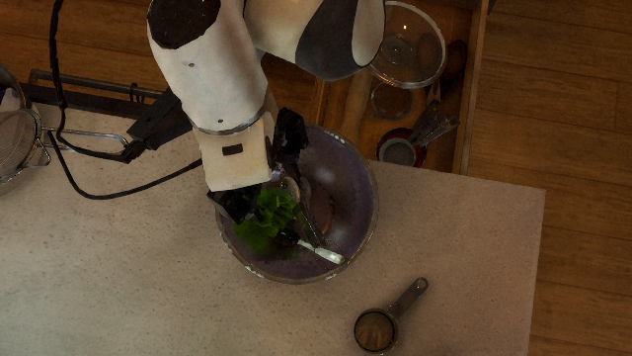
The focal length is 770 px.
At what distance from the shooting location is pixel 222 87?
69.8cm

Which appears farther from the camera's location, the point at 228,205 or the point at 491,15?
the point at 491,15

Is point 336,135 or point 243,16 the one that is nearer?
point 243,16

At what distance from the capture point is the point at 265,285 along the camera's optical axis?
3.231 feet

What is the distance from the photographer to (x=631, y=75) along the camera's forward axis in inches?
79.22

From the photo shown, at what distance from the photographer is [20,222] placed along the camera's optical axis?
99.8 centimetres

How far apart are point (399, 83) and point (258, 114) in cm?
56.8

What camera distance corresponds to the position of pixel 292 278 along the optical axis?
91.7 centimetres

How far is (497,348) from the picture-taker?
3.187 feet

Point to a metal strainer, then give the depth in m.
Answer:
[14, 145], 0.863 m

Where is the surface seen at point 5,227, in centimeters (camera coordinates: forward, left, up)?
(99.7, 40.0, -6.4)

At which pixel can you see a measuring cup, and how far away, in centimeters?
(388, 149), 132.2 centimeters

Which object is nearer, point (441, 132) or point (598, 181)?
point (441, 132)

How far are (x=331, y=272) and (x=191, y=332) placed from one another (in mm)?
203

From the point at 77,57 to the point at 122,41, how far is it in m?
0.124

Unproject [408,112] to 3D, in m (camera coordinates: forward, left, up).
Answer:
(1.350, -0.161, 0.114)

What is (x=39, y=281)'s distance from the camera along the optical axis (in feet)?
3.225

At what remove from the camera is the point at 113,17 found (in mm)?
2032

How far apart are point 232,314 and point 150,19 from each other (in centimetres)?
43.7
